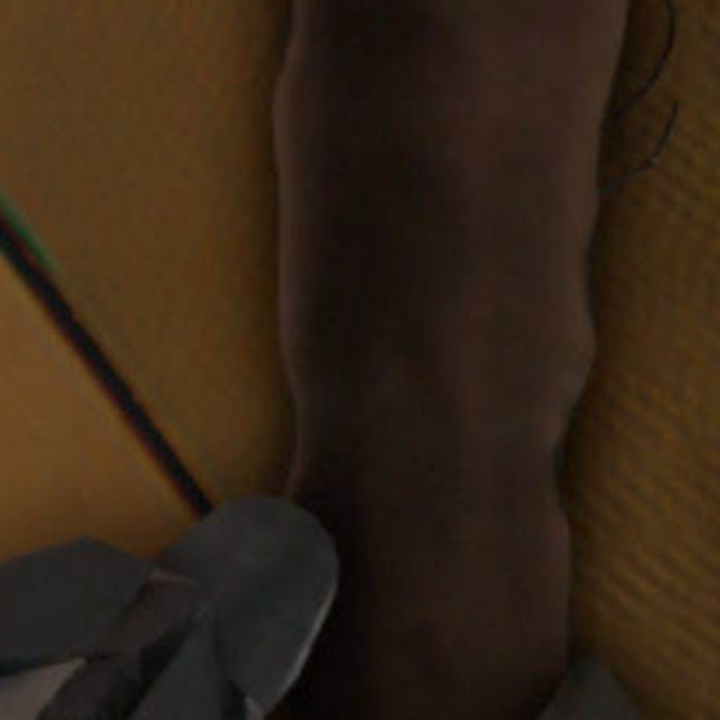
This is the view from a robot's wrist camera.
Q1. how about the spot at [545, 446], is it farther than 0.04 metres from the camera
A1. yep

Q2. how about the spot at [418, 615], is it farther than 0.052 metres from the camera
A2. yep

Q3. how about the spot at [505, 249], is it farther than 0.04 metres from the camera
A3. yep

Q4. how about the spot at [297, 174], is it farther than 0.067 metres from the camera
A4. yep

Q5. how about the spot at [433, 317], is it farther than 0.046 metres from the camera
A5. yep

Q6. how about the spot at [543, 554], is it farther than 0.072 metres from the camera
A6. yep

